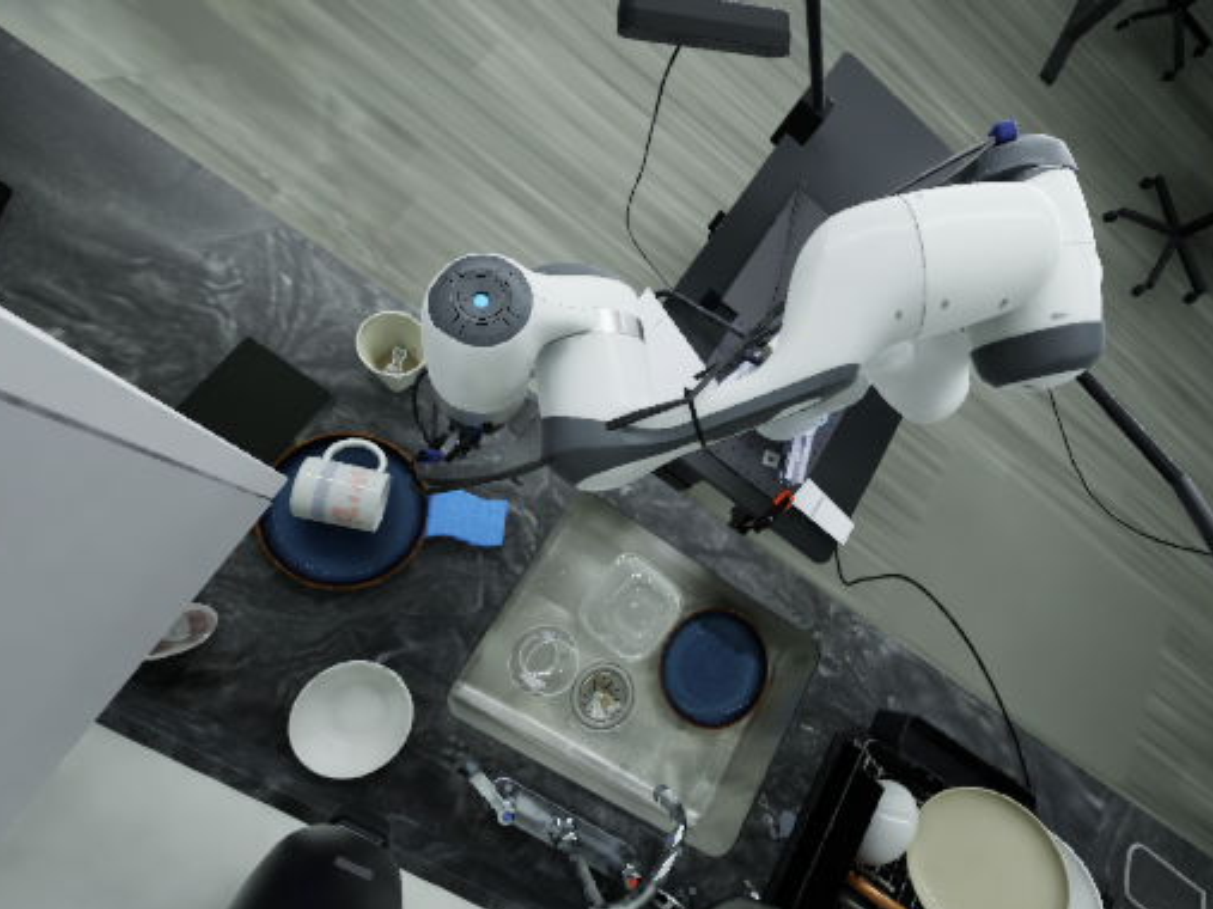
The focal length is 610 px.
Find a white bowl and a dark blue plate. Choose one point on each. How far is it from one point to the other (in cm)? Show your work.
White bowl: pixel (328, 711), depth ≈ 82.0 cm
Dark blue plate: pixel (709, 685), depth ≈ 114.4 cm
Gap in the image plane ≈ 54.3 cm
Depth gap = 114.4 - 82.0 = 32.4 cm
Total distance = √(gap in the image plane² + depth gap²) = √(54.3² + 32.4²) = 63.2 cm
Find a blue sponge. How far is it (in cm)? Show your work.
Pixel: (484, 529)
Edges: (428, 511), (504, 524)
Span in pixels = √((504 - 428)² + (524 - 511)²) = 77 px
Physical span ≈ 10.9 cm
Depth = focal length · physical span / span in pixels = 610 · 10.9 / 77 = 86.4 cm
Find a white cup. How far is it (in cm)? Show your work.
Pixel: (328, 489)
Edges: (299, 472), (389, 490)
Span in pixels = √((389 - 299)² + (490 - 472)²) = 92 px
Physical span ≈ 12.1 cm
Depth = focal length · physical span / span in pixels = 610 · 12.1 / 92 = 80.2 cm
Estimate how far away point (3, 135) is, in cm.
79.8
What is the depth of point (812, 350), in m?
0.45
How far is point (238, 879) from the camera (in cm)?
56.0
